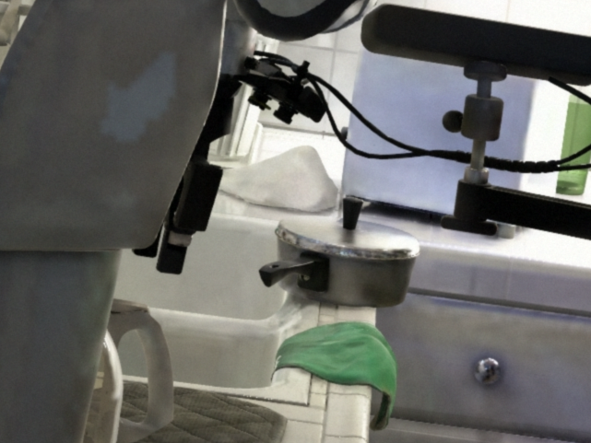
### Estimate depth: the spot at <140, 231>. Report lengths in feet. Format: JSON
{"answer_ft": 7.5}

### Is the distance from the camera to the silver pot at pixel <347, 285> greater than the distance to the spot at <160, 152>? Format: JSON
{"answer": true}

### Next, the distance between the spot at <181, 220> and the silver pot at pixel <347, 285>. Report lengths in feet. Format: JSON
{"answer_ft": 2.4}

### The cookware at pixel <325, 228> is how far from the camera (feet)? Format: JSON
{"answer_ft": 11.8}

